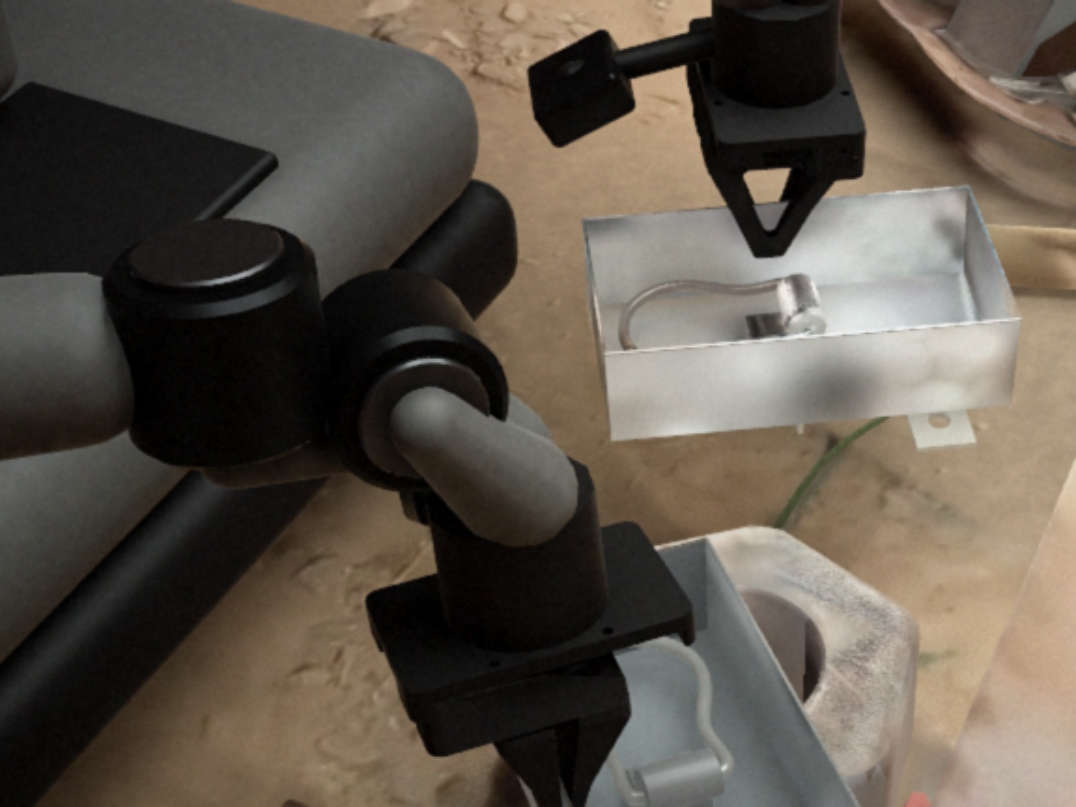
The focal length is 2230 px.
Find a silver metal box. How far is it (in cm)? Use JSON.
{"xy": [763, 348], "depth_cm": 97.9}
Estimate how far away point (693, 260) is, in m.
1.066
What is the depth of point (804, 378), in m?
0.994
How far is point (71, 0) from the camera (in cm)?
116.5
